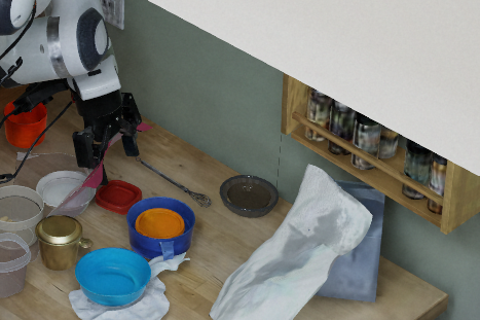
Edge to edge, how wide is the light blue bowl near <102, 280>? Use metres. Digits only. 0.11
